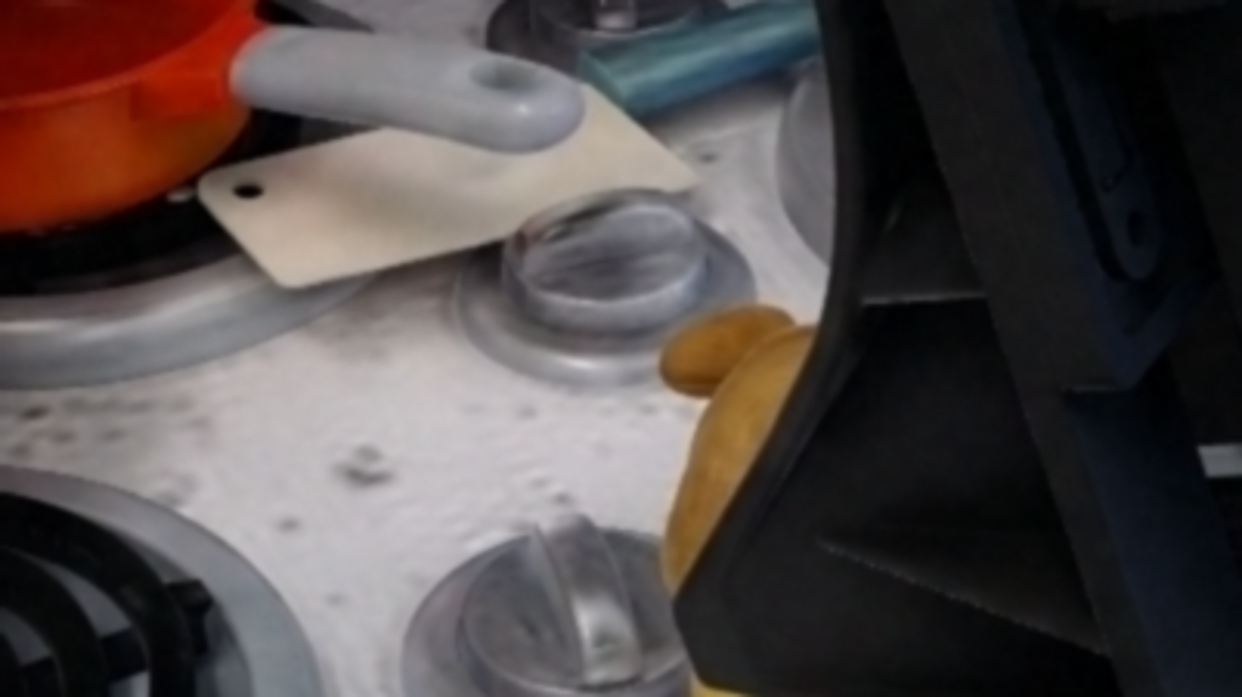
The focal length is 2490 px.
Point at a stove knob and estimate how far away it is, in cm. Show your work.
Position in the image: (580, 252)
Edges: (501, 260), (705, 260)
Span in the image = 705 - 501 = 204 px
Real span ≈ 3.6 cm
Depth = focal length * real span / span in the image = 2490 * 3.6 / 204 = 43.9 cm
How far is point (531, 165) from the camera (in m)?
0.460
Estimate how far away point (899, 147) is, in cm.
22.9
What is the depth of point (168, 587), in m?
0.356
